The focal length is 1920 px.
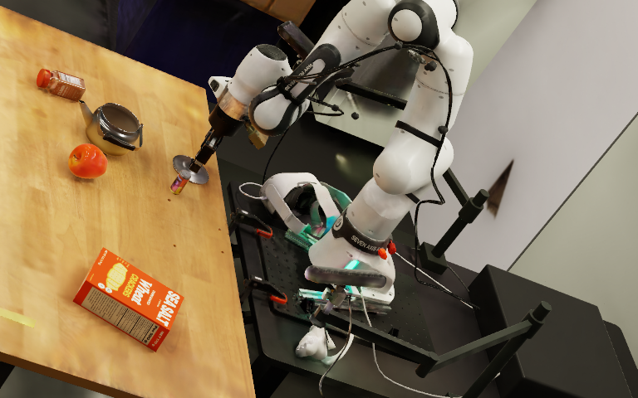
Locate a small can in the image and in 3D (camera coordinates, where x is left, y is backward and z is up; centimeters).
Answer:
(186, 176), at (29.7, -429.8, 5.1)

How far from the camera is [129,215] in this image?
163.89 inches

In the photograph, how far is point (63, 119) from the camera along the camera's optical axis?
169.40 inches

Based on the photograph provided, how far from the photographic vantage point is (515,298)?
4.626m

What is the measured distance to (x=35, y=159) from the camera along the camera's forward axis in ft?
13.541

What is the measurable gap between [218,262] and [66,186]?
1.235 feet

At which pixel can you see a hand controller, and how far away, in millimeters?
(309, 345), 4111 millimeters

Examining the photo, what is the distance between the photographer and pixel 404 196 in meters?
4.231

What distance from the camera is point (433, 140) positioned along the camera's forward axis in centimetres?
410.3

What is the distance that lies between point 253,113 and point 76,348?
73.8 cm

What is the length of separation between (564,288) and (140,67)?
63.24 inches

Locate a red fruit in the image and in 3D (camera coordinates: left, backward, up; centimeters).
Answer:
[90, 163], at (49.3, -412.3, 7.6)

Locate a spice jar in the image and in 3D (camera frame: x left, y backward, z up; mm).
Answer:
(62, 88), at (581, -4344, 252)

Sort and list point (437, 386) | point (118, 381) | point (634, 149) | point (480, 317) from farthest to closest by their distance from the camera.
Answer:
point (634, 149) → point (480, 317) → point (437, 386) → point (118, 381)

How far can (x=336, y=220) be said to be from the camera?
174.62 inches

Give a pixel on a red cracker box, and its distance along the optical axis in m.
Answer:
(144,309), 3.832 m

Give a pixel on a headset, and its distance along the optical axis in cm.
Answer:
(302, 192), 451.1 cm

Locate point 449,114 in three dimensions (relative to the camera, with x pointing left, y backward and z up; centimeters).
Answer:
(-27.6, -407.2, 18.1)

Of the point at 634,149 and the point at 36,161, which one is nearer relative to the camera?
the point at 36,161

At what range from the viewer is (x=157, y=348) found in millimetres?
3851

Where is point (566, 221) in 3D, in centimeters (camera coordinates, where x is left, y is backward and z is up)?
(-74.0, -571.1, -6.8)

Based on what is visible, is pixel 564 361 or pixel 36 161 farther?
pixel 564 361

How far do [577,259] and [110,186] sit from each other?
1.861 meters
